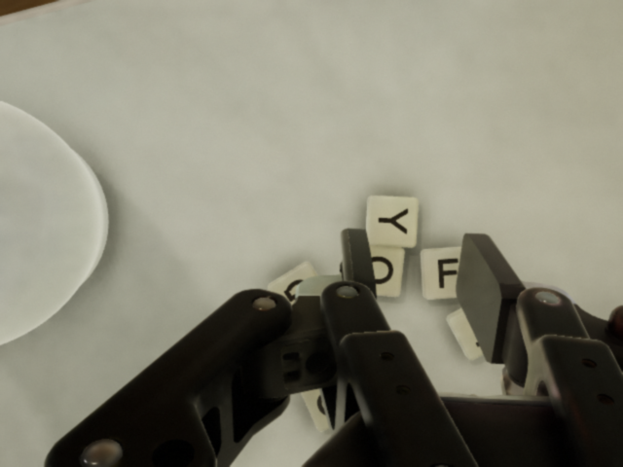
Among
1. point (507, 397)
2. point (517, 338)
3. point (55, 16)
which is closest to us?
point (507, 397)

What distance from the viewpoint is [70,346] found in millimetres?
222

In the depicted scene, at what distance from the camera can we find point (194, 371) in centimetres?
9.6

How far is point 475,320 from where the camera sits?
15.3cm

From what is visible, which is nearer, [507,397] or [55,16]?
[507,397]

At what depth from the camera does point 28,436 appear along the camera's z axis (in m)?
0.22

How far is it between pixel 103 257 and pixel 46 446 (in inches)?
3.17

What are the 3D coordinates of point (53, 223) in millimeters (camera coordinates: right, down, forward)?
(-72, -3, 154)

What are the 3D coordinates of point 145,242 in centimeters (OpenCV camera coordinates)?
(-6.6, 0.4, 21.9)

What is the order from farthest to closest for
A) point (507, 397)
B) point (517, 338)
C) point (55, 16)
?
point (55, 16), point (517, 338), point (507, 397)

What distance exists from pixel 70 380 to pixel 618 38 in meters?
0.25

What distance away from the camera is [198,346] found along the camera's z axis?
0.10 metres

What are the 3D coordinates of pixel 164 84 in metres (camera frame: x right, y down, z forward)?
(-0.057, -0.058, 0.216)

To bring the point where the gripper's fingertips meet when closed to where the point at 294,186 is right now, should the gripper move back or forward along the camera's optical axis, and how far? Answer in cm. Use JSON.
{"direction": "forward", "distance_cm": 4.7}

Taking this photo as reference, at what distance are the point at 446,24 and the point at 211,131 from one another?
0.10 m

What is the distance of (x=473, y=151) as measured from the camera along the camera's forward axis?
0.22m

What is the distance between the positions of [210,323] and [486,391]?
0.15 meters

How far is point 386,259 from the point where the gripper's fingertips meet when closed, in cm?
4.4

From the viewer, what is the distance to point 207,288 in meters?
0.22

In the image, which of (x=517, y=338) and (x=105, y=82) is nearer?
(x=517, y=338)

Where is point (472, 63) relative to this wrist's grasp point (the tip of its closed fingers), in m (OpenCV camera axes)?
(0.032, -0.074, 0.045)

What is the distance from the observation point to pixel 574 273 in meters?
0.22

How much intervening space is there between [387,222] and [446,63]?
66 mm

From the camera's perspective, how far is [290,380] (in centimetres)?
12.1

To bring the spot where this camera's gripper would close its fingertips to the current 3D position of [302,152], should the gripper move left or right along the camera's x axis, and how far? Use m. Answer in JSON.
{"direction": "left", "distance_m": 0.034}

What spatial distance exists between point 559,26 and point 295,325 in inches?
6.66
